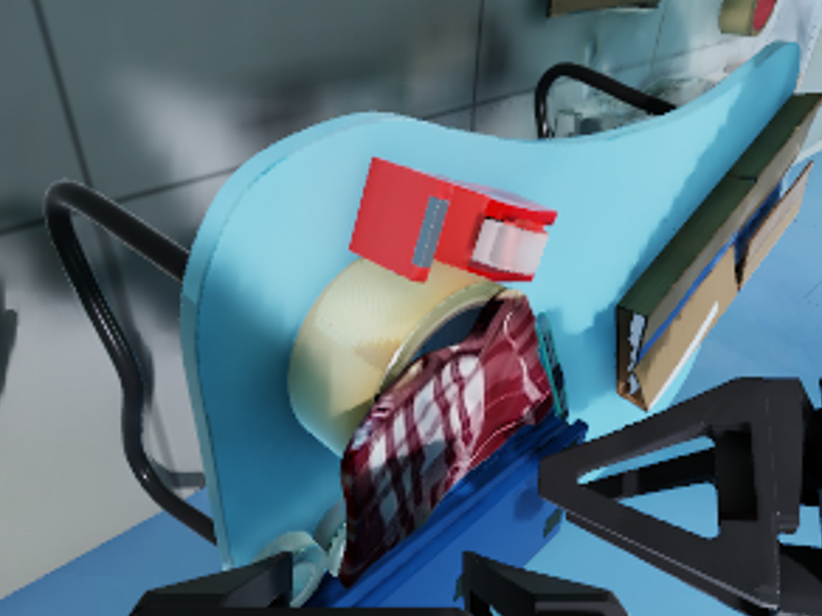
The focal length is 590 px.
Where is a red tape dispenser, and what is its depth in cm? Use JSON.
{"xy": [479, 240], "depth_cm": 23.7}
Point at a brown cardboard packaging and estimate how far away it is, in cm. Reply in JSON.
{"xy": [688, 262], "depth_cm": 45.2}
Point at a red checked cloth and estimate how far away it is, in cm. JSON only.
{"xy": [420, 454], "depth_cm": 21.9}
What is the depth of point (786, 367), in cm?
81.3
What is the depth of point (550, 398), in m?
0.272
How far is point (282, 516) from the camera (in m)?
0.276
